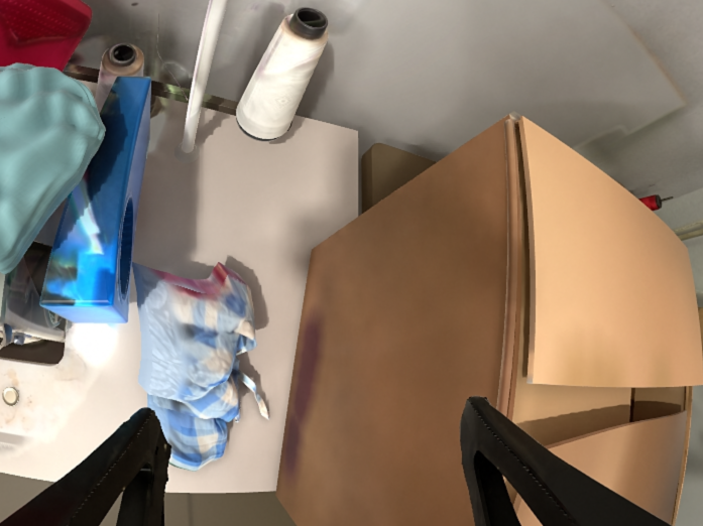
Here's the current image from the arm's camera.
Who is nearer to the camera, pixel (x=490, y=302) or the white thread cone located at (x=299, y=57)? Tell me briefly.
Pixel (x=490, y=302), by the look of it.
Which has the larger depth value, the crumpled patterned cloth located at (x=188, y=370) or pixel (x=427, y=515)? Tell me briefly.
It would be the crumpled patterned cloth located at (x=188, y=370).
Which sits further from the lens, pixel (x=666, y=243) or pixel (x=294, y=493)? Tell me briefly.
It would be pixel (x=294, y=493).
Which object has the greater depth, pixel (x=331, y=434) or pixel (x=567, y=363)? Tell me briefly.
The farther one is pixel (x=331, y=434).
I'd like to know the distance between the white thread cone located at (x=299, y=57) and the crumpled patterned cloth located at (x=188, y=370). (Unit: meters) Tell me briefly.
About 0.326 m, straight-line.
What is the distance between the camera and pixel (x=196, y=393) in meters? Tell me briefly.
Roughly 0.357 m from the viewpoint.
